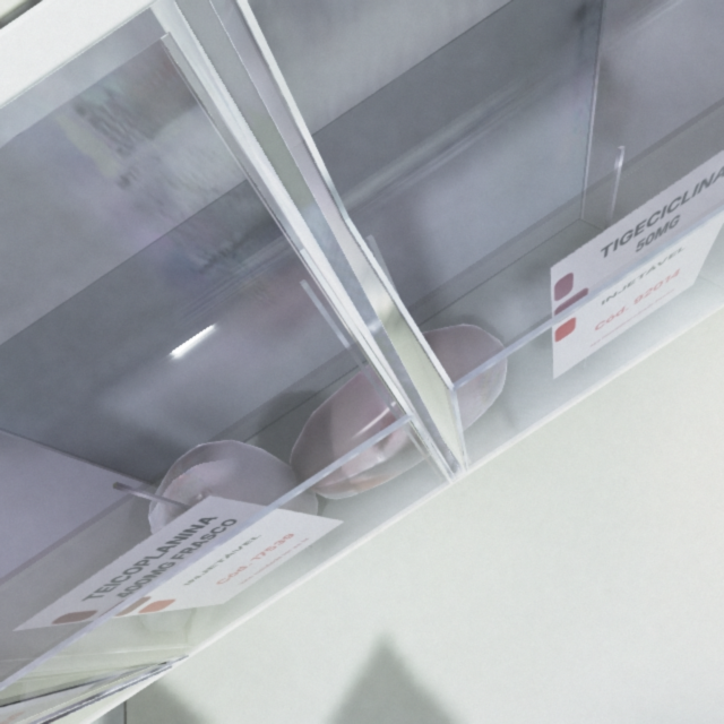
Looking at this photo, what's the depth of the point at (236, 629)?
1. 1591mm
2. 986mm
3. 378mm
4. 611mm
-> 3
Compute the depth of the point at (629, 584) in camera coordinates.
1. 287mm
2. 135mm
-> 1
hey which is further back, the point at (65, 709) or the point at (645, 484)
1. the point at (645, 484)
2. the point at (65, 709)
-> 1
In this image, is the point at (406, 310) over 40mm away from the camera?
1. No
2. Yes
-> 2
Tell me the distance from the camera to the point at (568, 651).
1. 139mm
2. 279mm
3. 197mm
-> 2
How far does the point at (406, 310) sit from the point at (462, 723)?
1. 178mm
2. 90mm
3. 353mm
-> 3
